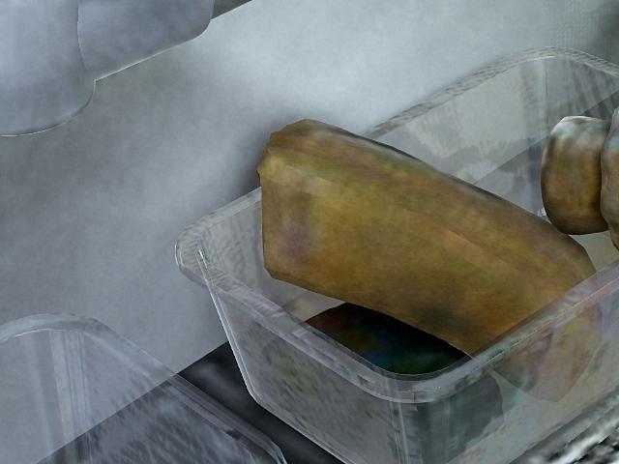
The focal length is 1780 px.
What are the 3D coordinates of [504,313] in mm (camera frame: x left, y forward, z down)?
(-55, 506, 23)

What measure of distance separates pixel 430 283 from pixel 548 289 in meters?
0.034

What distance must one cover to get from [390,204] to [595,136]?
0.238 feet

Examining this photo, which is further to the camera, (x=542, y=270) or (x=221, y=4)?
(x=542, y=270)

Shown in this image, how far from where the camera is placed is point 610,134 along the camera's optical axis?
530 millimetres

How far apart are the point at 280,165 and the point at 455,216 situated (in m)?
0.053

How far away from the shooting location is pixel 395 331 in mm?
537

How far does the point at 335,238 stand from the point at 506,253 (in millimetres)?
49

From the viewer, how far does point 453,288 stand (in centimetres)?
50.7

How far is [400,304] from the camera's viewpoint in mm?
512

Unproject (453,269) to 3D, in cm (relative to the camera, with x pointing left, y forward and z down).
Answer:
(-4.1, 50.6, 1.1)

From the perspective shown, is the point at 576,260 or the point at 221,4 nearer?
the point at 221,4

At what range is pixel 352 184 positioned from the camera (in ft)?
1.688

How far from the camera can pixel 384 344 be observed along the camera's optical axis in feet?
1.747

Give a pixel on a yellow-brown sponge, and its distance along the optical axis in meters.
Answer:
(468, 261), 0.505 meters

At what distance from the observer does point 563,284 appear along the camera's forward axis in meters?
0.512

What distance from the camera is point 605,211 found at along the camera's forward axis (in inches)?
20.72

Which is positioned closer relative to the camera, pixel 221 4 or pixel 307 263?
pixel 221 4
